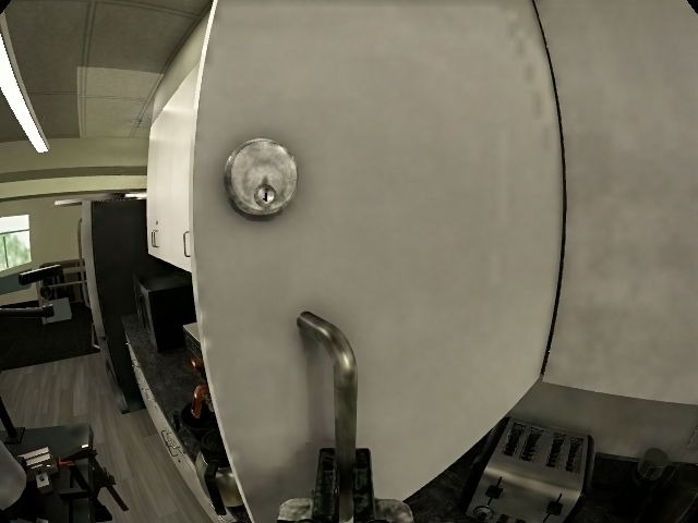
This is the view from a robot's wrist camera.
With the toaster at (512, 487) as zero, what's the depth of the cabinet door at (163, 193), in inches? Approximately 40.6 inches.
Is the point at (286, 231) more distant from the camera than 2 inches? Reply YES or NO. YES.
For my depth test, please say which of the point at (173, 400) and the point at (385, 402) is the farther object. The point at (173, 400).
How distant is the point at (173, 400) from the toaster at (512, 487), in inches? Approximately 44.8 inches.
